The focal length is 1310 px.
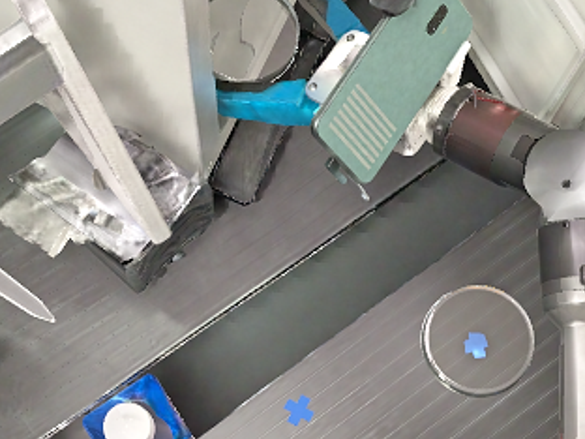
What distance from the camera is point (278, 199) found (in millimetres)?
1144

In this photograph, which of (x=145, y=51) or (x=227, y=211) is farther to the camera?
(x=227, y=211)

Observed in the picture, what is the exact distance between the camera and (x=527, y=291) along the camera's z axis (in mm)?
1122

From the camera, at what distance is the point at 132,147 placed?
104.0 centimetres

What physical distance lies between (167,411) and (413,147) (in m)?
0.315

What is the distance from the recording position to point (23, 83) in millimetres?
792

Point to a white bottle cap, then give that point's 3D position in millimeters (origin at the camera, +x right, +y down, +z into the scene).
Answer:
(132, 419), at (-130, 162, 1056)

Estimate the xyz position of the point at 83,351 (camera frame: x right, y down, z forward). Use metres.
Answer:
(-0.177, 0.112, 1.105)

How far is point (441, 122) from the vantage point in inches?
37.05

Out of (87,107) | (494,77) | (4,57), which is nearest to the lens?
(4,57)

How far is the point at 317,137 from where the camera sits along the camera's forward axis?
88.4cm

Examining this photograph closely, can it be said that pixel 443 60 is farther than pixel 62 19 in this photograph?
Yes

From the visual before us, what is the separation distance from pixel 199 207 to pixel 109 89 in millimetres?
133

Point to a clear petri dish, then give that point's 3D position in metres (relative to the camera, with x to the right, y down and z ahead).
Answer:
(464, 344), at (0.144, 0.104, 1.097)

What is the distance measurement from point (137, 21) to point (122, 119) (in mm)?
227

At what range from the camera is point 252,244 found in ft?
3.716

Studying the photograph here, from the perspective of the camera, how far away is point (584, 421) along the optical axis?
2.836 feet

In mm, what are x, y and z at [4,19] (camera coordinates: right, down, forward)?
(-207, -144, 939)

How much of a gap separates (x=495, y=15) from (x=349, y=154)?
8.43 inches
